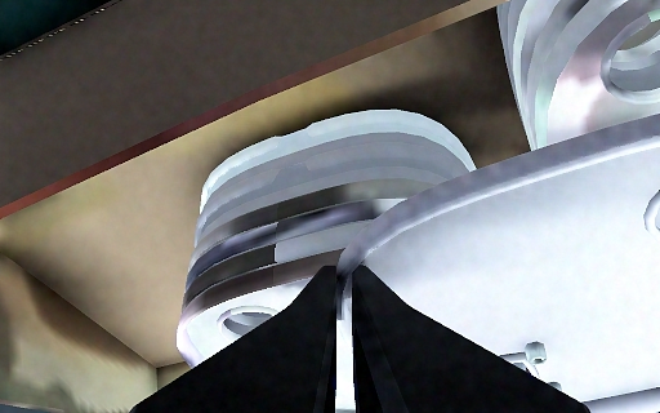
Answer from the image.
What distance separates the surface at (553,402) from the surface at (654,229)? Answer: That's roughly 75 mm.
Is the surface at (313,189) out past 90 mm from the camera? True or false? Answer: True.
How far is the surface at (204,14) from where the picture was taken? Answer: 151 mm.
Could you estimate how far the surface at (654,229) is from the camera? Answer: The camera is 124 mm from the surface at (654,229).
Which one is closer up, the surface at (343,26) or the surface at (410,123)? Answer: The surface at (343,26) sits closer.
